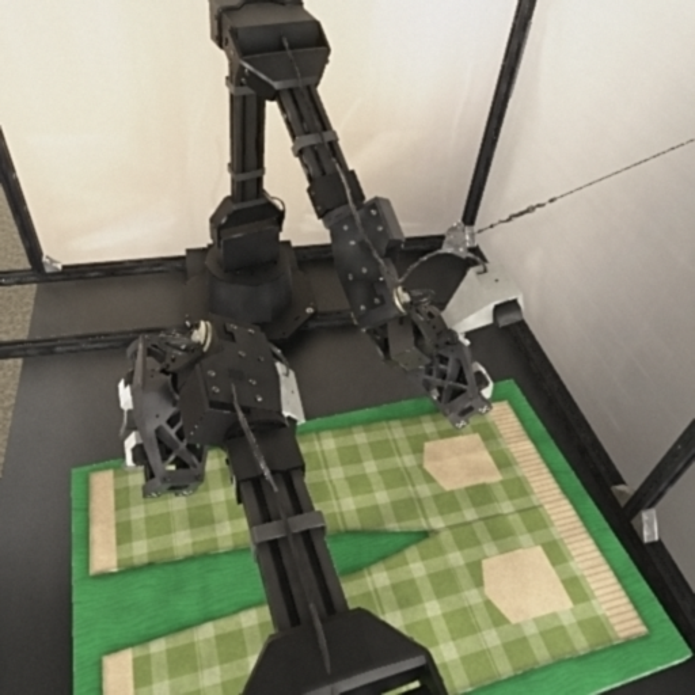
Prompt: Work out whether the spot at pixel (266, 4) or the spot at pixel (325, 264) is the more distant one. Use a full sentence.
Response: As for the spot at pixel (266, 4) and the spot at pixel (325, 264), the farther away is the spot at pixel (325, 264).

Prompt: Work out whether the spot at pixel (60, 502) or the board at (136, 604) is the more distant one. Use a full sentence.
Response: As for the spot at pixel (60, 502) and the board at (136, 604), the farther away is the spot at pixel (60, 502).

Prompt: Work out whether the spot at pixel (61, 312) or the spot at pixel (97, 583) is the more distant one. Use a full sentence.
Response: As for the spot at pixel (61, 312) and the spot at pixel (97, 583), the farther away is the spot at pixel (61, 312).

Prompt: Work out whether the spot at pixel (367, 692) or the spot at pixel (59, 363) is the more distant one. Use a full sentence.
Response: As for the spot at pixel (367, 692) and the spot at pixel (59, 363), the farther away is the spot at pixel (59, 363).

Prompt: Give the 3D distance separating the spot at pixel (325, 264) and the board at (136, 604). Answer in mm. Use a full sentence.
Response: Measured in 3D, the distance from the spot at pixel (325, 264) to the board at (136, 604) is 659 millimetres.

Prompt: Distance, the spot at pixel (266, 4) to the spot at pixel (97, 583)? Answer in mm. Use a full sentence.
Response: The estimated distance from the spot at pixel (97, 583) to the spot at pixel (266, 4) is 601 millimetres.

